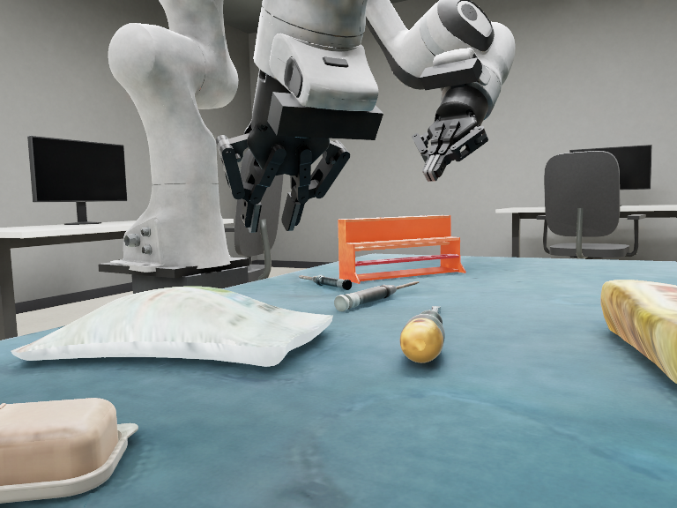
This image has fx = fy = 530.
[request] Distance between point column 327, row 167 and the orange rack at column 368, row 239 please
[reply] ~0.220 metres.
[request] How far from the camera would you say the white snack bag at column 179, row 317 is?
[reply] ~0.372 metres.
[request] How much further from the lens than the small black screwdriver at column 321, row 282 is point column 477, row 41?
[reply] ~0.166 metres.
[request] How much farther away does point column 327, row 167 sit than point column 268, row 48?
[reply] ~0.116 metres.
[request] Can you see whether point column 293, row 118 or the orange rack at column 368, row 239 is farther from the camera?
[reply] The orange rack at column 368, row 239.
[request] What's the distance from my viewpoint to point column 167, row 171?
[reply] ~0.865 metres.
